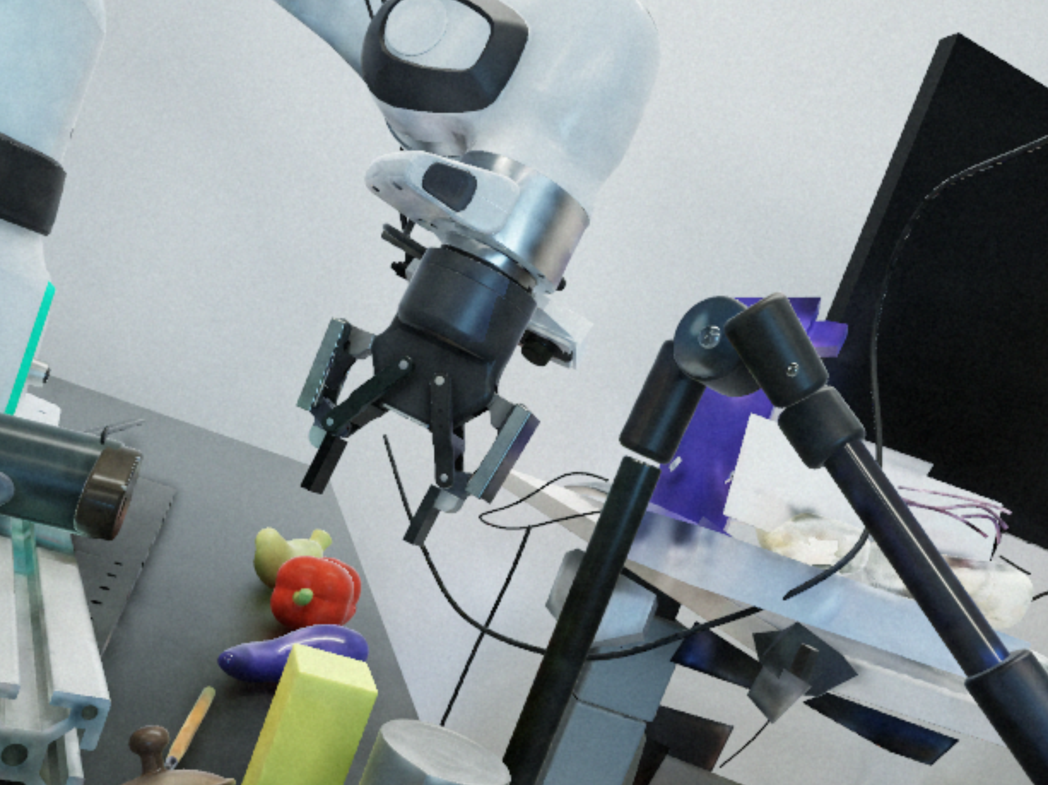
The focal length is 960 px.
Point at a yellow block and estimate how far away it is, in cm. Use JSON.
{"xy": [308, 715], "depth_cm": 33.0}
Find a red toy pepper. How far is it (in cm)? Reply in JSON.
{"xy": [325, 594], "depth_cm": 56.2}
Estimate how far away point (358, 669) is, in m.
0.350
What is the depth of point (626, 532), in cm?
38.1
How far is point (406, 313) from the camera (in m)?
0.570
